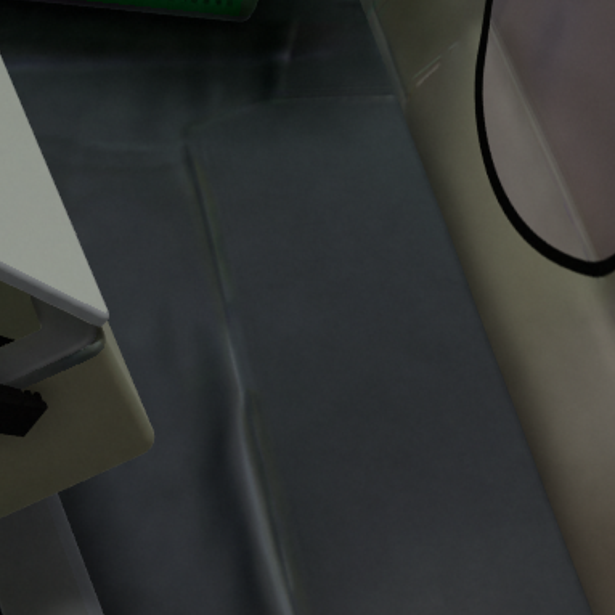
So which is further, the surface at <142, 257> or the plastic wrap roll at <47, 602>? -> The surface at <142, 257>
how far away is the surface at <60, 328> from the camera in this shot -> 50.3 centimetres
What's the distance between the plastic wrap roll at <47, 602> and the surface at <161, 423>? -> 14.0 centimetres
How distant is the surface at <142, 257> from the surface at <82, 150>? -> 8.8 centimetres
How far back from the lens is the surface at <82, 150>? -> 81.7 centimetres
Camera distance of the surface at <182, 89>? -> 86.5 centimetres
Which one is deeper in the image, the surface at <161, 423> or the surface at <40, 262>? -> The surface at <161, 423>
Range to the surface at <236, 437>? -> 69.8 centimetres
